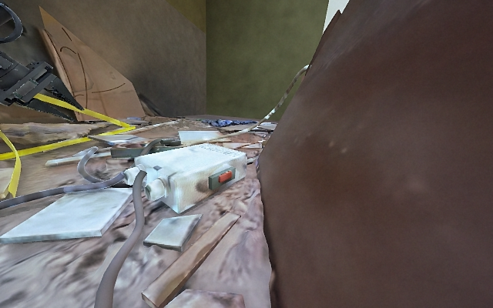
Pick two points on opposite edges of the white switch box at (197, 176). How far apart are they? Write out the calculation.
Real size ~ 17.3 cm
Edge pixels: (144, 187), (246, 167)
Apparent size = sqrt((246 - 144)**2 + (187 - 167)**2) = 104 px
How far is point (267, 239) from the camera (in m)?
0.17
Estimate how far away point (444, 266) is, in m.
0.05
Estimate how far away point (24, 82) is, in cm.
27.8
